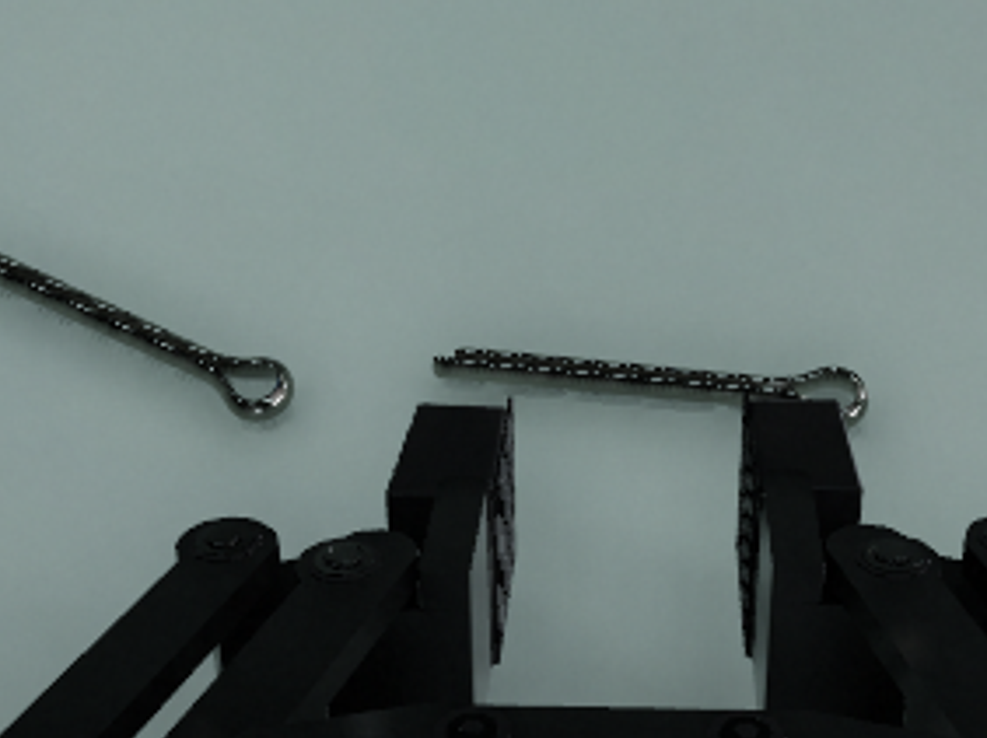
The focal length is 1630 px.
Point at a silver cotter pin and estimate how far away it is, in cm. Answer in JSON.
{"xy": [652, 386], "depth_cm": 19.7}
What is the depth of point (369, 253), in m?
0.21
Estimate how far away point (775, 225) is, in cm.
21.5
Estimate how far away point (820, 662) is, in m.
0.12
